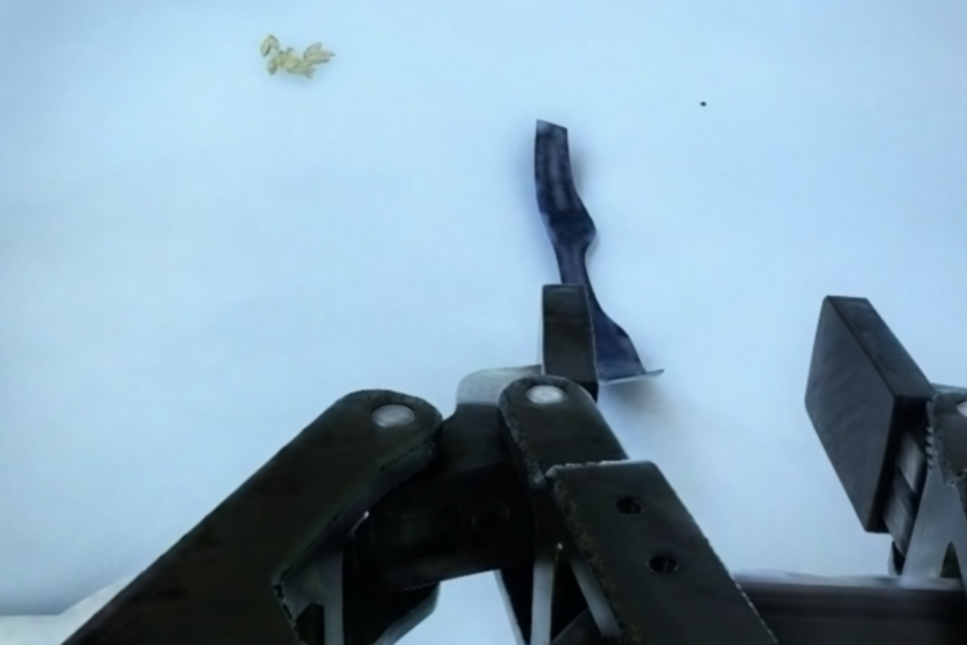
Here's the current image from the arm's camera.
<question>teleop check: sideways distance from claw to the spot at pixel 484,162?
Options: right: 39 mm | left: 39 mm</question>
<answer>left: 39 mm</answer>
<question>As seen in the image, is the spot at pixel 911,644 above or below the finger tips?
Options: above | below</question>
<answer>below</answer>
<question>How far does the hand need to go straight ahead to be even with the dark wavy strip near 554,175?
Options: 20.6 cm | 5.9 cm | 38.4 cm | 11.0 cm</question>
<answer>11.0 cm</answer>
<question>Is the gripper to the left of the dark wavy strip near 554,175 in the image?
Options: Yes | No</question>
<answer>No</answer>
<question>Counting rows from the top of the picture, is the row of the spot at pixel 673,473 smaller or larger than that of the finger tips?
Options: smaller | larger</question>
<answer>larger</answer>
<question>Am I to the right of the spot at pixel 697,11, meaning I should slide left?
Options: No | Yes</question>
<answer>No</answer>
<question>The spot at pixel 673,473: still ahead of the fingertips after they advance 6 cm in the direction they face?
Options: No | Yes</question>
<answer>No</answer>
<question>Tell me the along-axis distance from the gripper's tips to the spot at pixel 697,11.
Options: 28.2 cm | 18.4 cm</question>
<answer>18.4 cm</answer>
